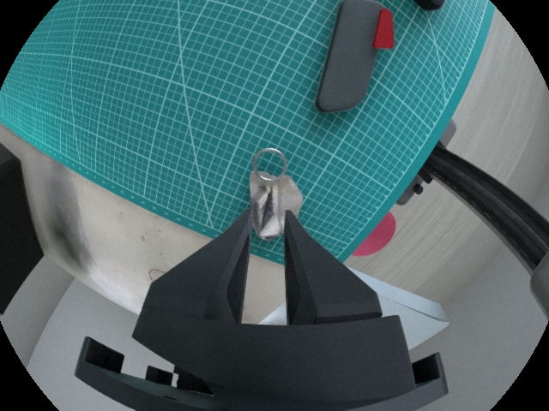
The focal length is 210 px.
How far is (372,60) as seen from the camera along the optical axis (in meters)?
0.073

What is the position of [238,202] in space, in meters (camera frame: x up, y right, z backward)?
(0.002, -0.022, -0.126)

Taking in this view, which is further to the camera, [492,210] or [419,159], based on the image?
[492,210]

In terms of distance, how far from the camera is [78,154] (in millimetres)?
104

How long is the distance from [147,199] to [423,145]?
18.9 centimetres

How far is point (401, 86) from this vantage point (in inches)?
3.40

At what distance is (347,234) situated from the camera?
0.459 feet

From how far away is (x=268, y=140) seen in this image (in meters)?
0.106

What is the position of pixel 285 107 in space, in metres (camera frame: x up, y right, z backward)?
(0.050, 0.005, -0.097)

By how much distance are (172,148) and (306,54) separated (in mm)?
90

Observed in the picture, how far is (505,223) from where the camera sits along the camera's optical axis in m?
0.238

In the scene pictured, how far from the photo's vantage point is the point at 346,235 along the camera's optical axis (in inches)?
5.54

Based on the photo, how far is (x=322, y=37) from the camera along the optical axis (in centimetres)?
7.6

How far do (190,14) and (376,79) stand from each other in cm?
10.5

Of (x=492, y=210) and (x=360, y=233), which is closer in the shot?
(x=360, y=233)

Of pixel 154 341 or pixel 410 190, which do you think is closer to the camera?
pixel 154 341

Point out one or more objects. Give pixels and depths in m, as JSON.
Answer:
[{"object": "dark grey rounded slab", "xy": [353, 72], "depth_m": 0.077}]

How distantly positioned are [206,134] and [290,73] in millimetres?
55
